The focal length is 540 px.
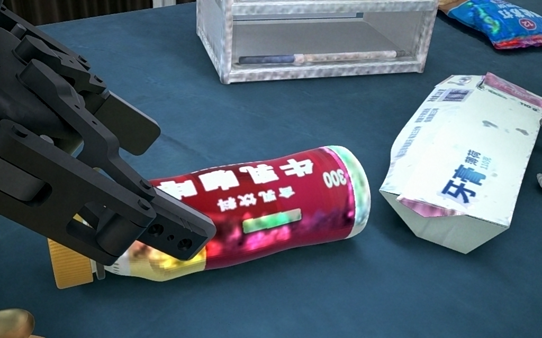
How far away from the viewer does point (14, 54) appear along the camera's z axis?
220mm

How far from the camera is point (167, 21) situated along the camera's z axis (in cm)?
62.9

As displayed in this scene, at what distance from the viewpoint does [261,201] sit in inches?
10.94

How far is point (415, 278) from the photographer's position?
30.6cm

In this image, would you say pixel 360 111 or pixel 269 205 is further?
pixel 360 111

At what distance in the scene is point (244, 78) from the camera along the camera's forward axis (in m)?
0.501

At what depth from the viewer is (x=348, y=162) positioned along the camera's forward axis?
0.301m

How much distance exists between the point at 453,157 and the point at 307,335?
164 mm

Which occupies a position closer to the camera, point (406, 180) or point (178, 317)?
point (178, 317)

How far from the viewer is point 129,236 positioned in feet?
0.618

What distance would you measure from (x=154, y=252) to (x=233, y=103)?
0.232 meters

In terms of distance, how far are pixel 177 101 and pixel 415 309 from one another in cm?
27.2

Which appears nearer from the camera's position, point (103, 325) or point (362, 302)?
point (103, 325)

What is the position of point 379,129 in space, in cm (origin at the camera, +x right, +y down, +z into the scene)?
(8.9, -3.3, 44.9)

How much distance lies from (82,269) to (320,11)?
327 mm

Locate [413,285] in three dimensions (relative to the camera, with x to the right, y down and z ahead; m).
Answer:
(0.079, 0.065, 0.301)

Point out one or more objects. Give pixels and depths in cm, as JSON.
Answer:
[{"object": "white paper box", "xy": [482, 133], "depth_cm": 39.2}]

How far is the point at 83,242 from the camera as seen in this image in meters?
0.183
